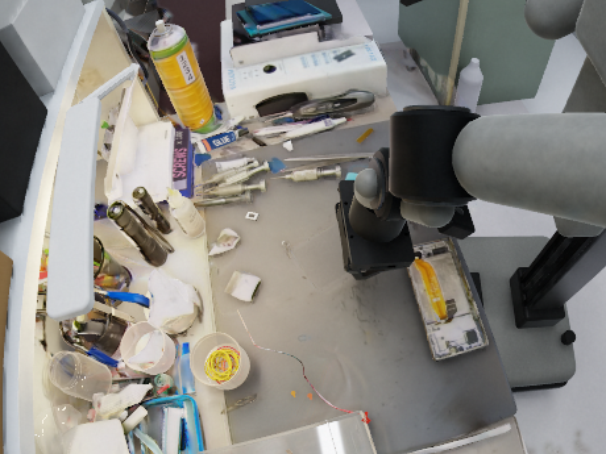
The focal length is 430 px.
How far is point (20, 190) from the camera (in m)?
0.29
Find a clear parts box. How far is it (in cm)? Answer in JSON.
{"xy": [348, 449], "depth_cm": 46.0}
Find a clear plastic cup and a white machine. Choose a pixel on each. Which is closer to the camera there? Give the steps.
Clear plastic cup: at (198, 353), depth ≈ 50.1 cm
White machine: at (248, 74), depth ≈ 68.7 cm
Comparison: 50.1 < 68.7
Answer: clear plastic cup
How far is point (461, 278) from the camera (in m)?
0.55
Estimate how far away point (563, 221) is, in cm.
60.8
